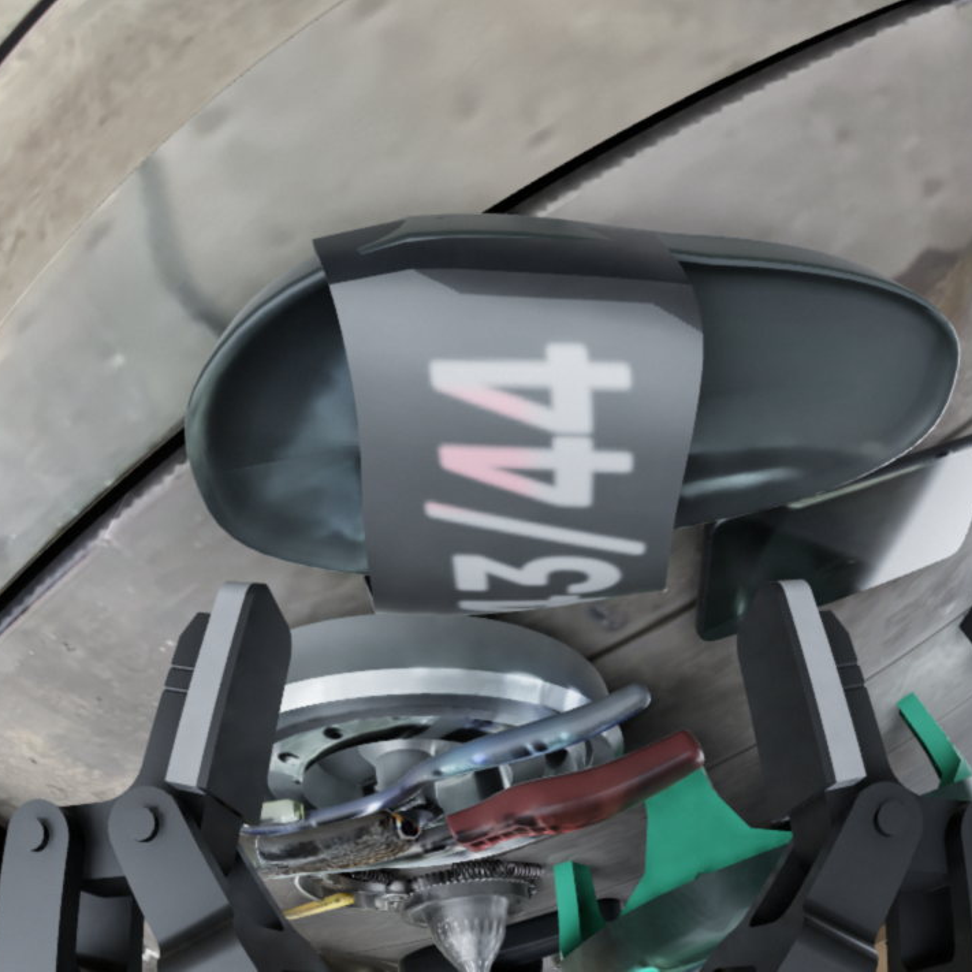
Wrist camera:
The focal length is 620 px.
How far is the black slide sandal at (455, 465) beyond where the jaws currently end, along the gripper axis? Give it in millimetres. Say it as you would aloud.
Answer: Twenty-two millimetres.
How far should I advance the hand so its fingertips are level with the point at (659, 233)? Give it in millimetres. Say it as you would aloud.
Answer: Eighty-three millimetres.
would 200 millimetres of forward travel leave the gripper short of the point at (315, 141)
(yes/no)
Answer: No.
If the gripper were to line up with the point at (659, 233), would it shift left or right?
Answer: Right.
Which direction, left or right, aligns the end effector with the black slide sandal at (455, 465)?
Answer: Left.
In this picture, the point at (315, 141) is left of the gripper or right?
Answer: Left.
